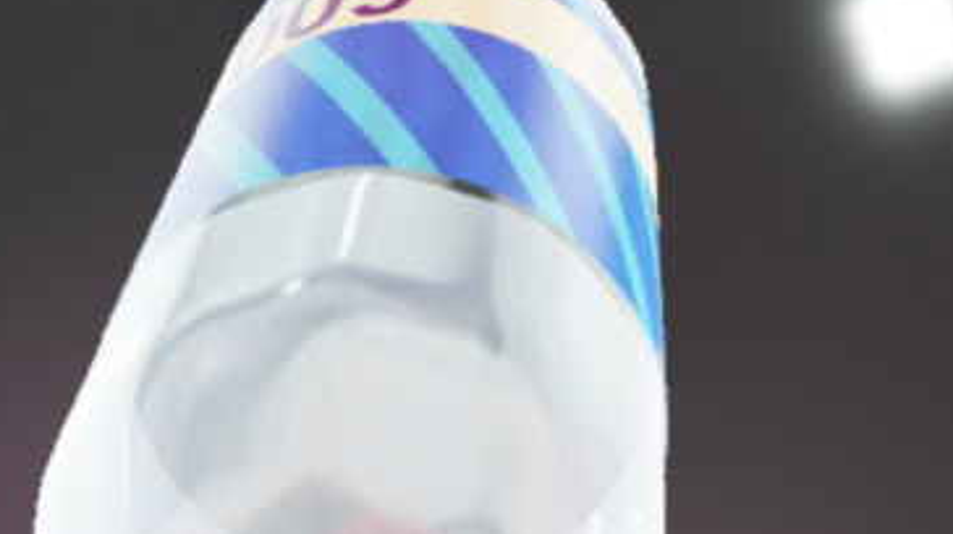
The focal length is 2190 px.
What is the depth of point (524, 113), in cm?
25.6
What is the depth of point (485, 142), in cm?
24.3
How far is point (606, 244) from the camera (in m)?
0.24
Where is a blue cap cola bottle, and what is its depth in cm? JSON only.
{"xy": [378, 231], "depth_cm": 21.7}
